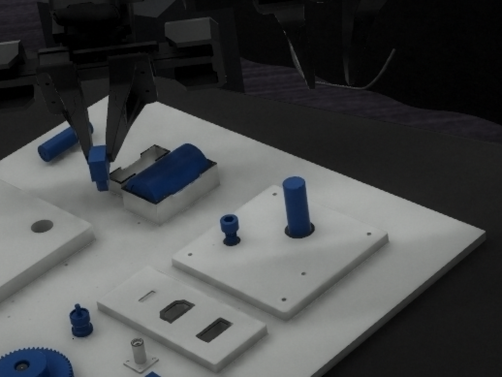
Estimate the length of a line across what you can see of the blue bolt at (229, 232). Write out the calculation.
Real size ≈ 2.2 cm
Opposite edges: (229, 214), (229, 244)
Size in the image = 244 - 214 = 30 px
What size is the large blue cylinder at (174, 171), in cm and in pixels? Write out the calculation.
Real size ≈ 6.0 cm
Opposite edges: (139, 194), (203, 153)
Size in the image = √((203 - 139)² + (194 - 153)²) = 76 px
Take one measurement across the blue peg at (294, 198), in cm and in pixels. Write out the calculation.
Real size ≈ 4.4 cm
Opposite edges: (292, 176), (300, 236)
Size in the image = √((300 - 292)² + (236 - 176)²) = 61 px
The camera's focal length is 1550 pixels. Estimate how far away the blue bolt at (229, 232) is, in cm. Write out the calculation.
Distance from the camera = focal length × real size / size in the image = 1550 × 2.2 / 30 = 113.7 cm
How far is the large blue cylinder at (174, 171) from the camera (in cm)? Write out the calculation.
Distance from the camera = focal length × real size / size in the image = 1550 × 6.0 / 76 = 122.4 cm
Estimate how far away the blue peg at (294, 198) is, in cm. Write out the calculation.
Distance from the camera = focal length × real size / size in the image = 1550 × 4.4 / 61 = 111.8 cm
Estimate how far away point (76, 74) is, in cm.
113.0
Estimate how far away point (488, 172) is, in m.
1.170
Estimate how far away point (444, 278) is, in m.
1.067
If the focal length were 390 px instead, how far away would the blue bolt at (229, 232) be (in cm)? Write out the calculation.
Distance from the camera = focal length × real size / size in the image = 390 × 2.2 / 30 = 28.6 cm
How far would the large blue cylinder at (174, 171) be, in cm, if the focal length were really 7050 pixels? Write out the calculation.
Distance from the camera = focal length × real size / size in the image = 7050 × 6.0 / 76 = 556.6 cm
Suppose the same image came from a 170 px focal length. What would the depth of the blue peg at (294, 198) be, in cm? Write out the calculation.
Distance from the camera = focal length × real size / size in the image = 170 × 4.4 / 61 = 12.3 cm
